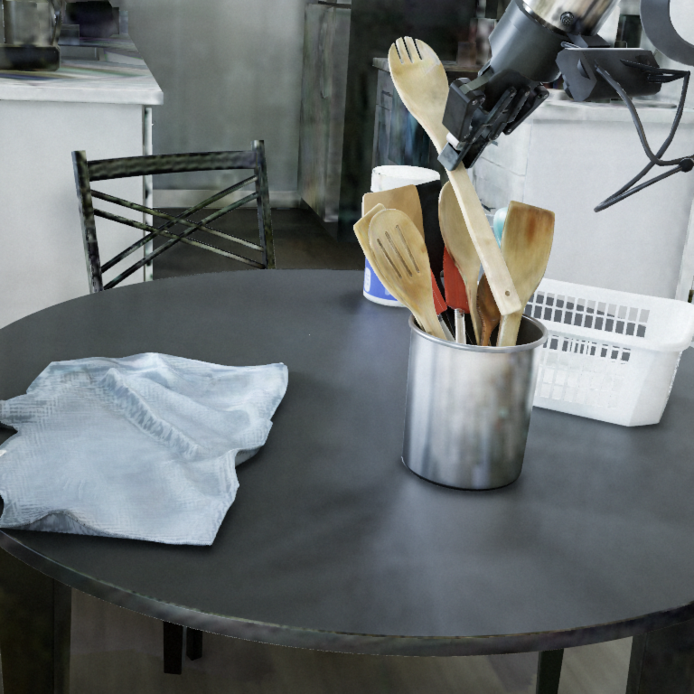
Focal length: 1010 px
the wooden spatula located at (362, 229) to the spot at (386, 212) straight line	3 cm
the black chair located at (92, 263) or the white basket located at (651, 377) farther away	the black chair
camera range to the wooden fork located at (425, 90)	102 cm
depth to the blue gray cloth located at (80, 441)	107 cm
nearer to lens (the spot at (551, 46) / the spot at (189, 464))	the spot at (551, 46)
